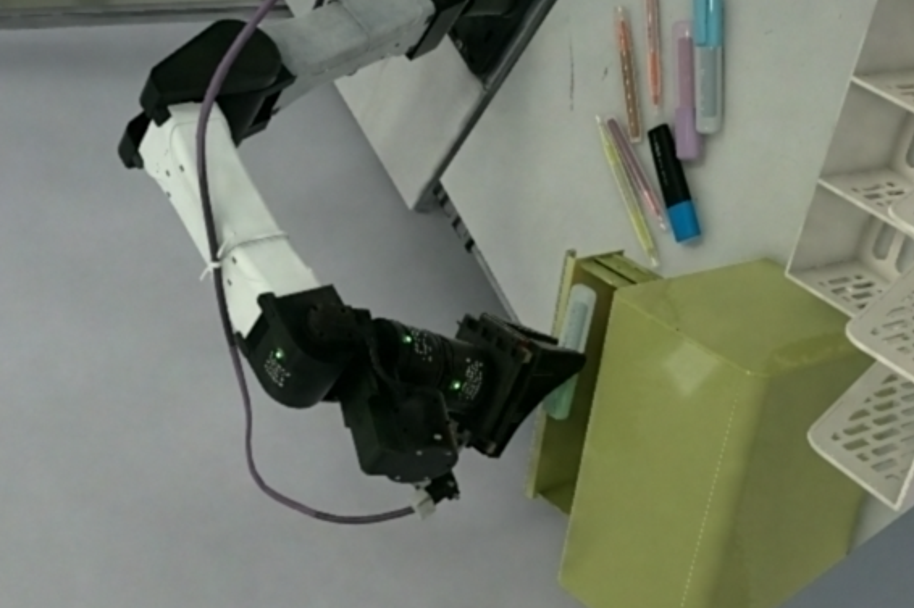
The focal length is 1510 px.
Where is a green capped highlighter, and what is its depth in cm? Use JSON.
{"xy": [578, 307], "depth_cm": 126.3}
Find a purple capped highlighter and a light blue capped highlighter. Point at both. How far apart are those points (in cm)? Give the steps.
Purple capped highlighter: pixel (687, 42), depth ≈ 131.1 cm
Light blue capped highlighter: pixel (711, 99), depth ≈ 130.7 cm
Offset in the image plane ≈ 5.4 cm
Depth offset = 131.1 - 130.7 = 0.4 cm
Distance = √(offset in the image plane² + depth offset²) = √(5.4² + 0.4²) = 5.4 cm
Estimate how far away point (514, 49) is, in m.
1.501
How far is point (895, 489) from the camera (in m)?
0.943
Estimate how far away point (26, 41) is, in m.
1.550
